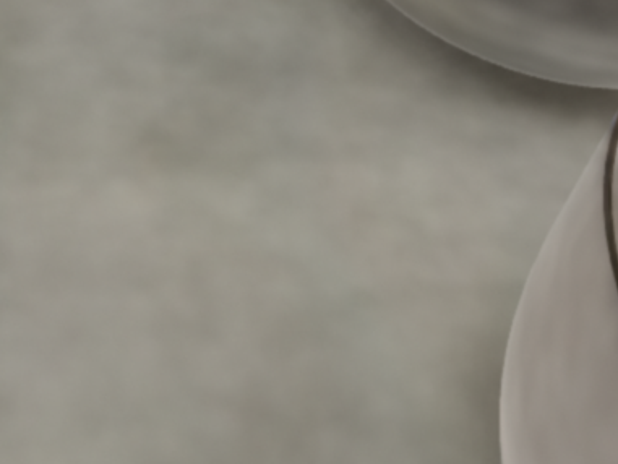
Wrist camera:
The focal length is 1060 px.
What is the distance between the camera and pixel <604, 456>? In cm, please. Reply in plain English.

Pixel <604, 456> sits 12.6 cm from the camera.

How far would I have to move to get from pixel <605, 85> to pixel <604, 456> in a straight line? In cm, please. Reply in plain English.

As the crow flies, pixel <605, 85> to pixel <604, 456> is 13.3 cm.

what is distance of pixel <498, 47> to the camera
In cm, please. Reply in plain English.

Seen from the camera, pixel <498, 47> lies at a depth of 23.4 cm.

